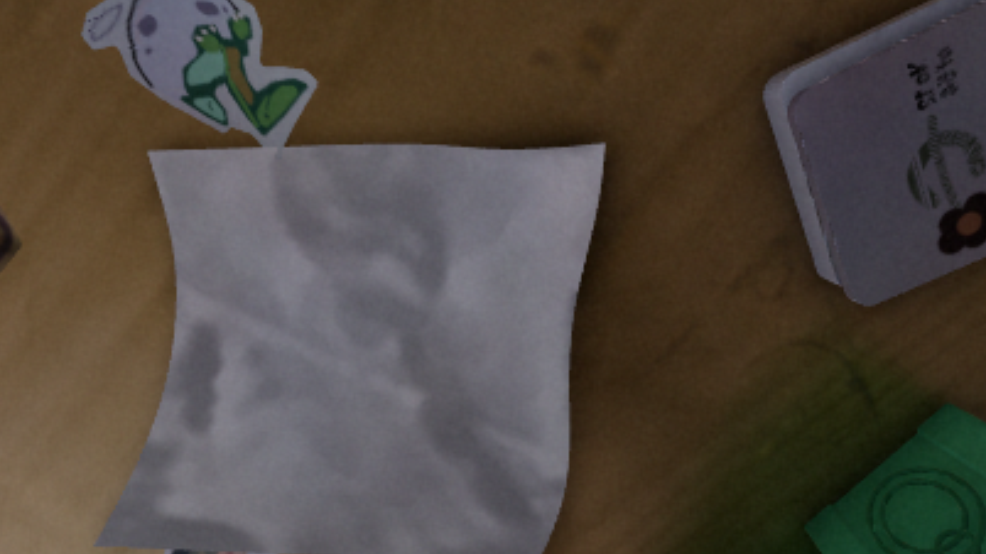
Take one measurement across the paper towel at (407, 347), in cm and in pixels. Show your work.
Physical span ≈ 13.4 cm
Opposite edges: (174, 337), (568, 354)
Span in the image = √((568 − 174)² + (354 − 337)²) = 394 px
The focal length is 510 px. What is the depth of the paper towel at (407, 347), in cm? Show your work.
Depth = focal length × physical span / span in the image = 510 × 13.4 / 394 = 17.3 cm
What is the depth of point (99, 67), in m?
0.15
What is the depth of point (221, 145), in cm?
15.7
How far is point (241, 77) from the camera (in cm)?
15.1
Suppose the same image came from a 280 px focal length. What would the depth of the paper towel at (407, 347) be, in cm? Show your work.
Depth = focal length × physical span / span in the image = 280 × 13.4 / 394 = 9.5 cm
